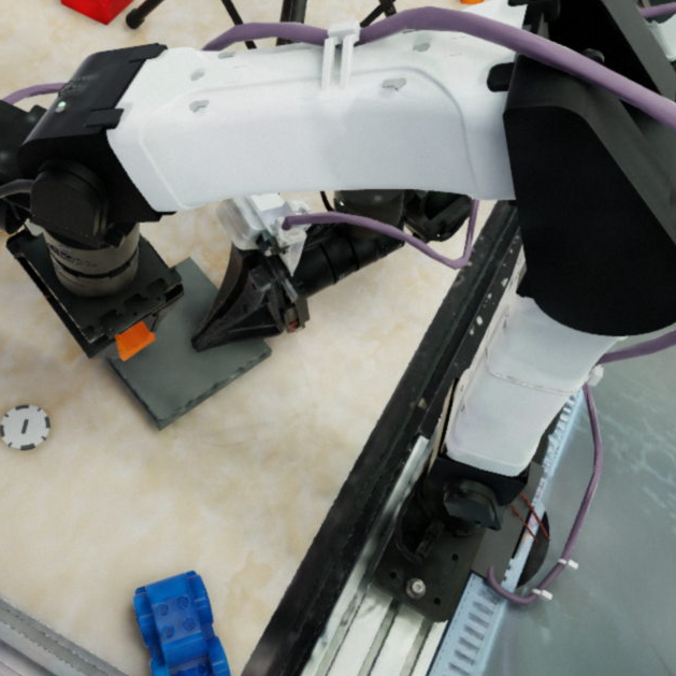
- Is the small blue toy near (185,633) in excess of 100 centimetres from the lens?
= no
- depth from camera for point (492,642)
Measure in cm. Leave out the unit.
= 60.6
- How far is point (492,642) located from the small blue toy near (185,633) in cm? Leave out the unit.
= 25.4
